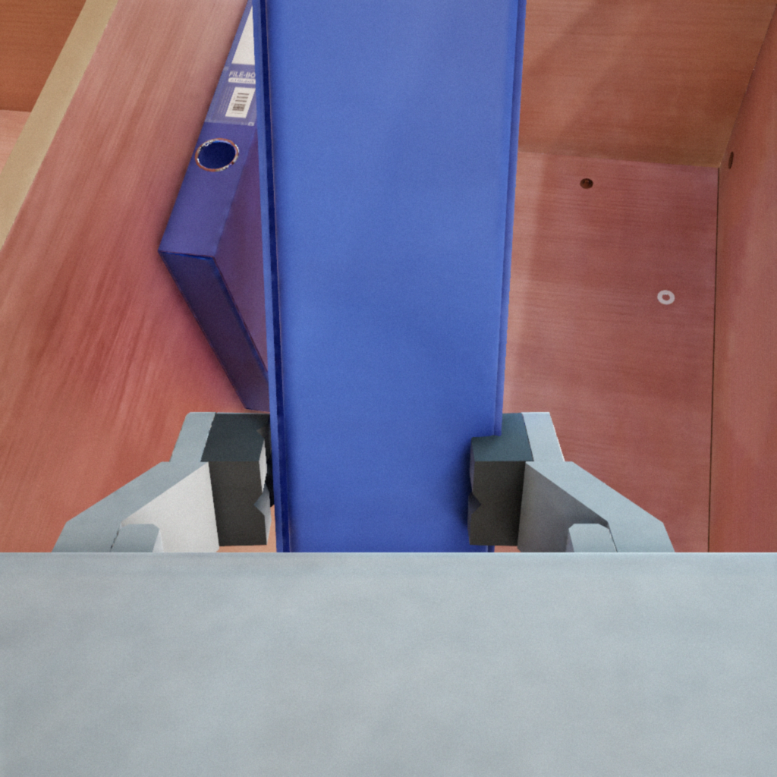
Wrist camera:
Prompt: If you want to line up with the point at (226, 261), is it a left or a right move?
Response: left

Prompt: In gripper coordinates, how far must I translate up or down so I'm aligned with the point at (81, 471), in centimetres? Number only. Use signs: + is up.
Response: -20.7

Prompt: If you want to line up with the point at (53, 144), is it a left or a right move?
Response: left

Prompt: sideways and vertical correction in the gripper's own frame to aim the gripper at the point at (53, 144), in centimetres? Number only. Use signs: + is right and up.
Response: [-16.1, -2.9]

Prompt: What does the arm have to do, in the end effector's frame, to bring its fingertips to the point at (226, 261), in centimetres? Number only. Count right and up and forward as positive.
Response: [-10.2, -13.3, 40.0]

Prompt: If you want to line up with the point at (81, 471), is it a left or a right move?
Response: left

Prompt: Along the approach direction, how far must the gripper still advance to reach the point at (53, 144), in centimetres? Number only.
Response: 29.8

